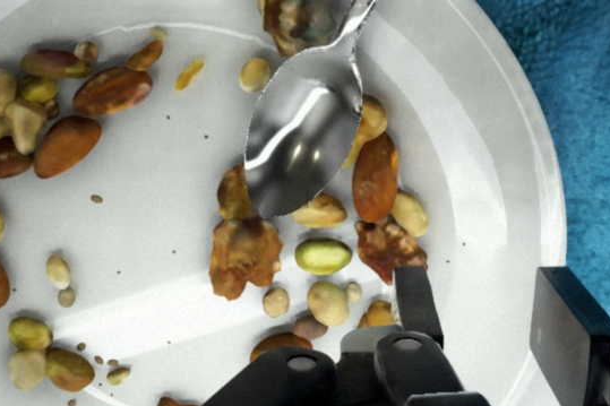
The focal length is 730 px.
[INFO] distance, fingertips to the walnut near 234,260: 2.9 in
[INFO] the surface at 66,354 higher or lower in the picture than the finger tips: lower
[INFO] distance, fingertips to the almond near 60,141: 4.7 in
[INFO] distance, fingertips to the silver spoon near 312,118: 2.7 in
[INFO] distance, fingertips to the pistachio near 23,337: 5.4 in
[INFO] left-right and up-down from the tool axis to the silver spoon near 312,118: left: 1.5 in / up: 1.4 in
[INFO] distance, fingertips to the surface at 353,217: 2.2 in
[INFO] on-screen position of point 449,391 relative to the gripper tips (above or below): below
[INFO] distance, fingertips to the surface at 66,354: 5.1 in
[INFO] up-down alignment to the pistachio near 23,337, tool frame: down: 1.1 in
